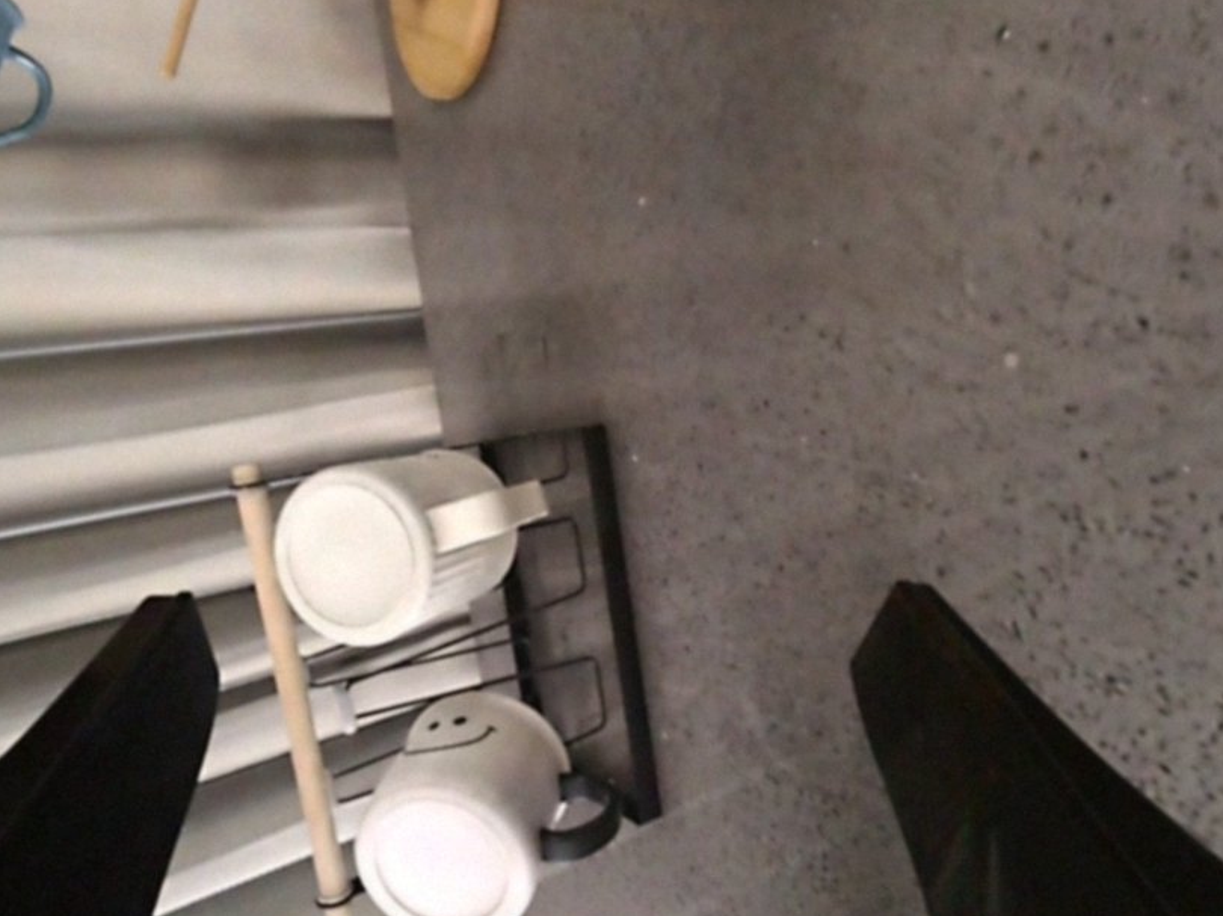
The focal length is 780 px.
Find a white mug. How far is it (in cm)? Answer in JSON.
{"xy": [461, 783], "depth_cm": 34.6}
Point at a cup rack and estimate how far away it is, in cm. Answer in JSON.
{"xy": [310, 758], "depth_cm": 39.7}
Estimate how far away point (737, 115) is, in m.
0.293
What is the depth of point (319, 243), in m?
0.535
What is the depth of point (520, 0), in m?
0.398
